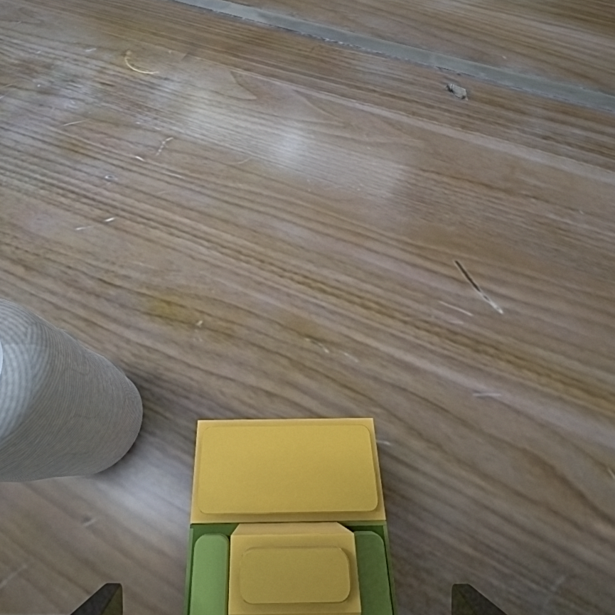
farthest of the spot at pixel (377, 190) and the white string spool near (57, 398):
The spot at pixel (377, 190).
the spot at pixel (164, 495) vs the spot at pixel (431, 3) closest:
The spot at pixel (164, 495).
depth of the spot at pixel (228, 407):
187 mm.
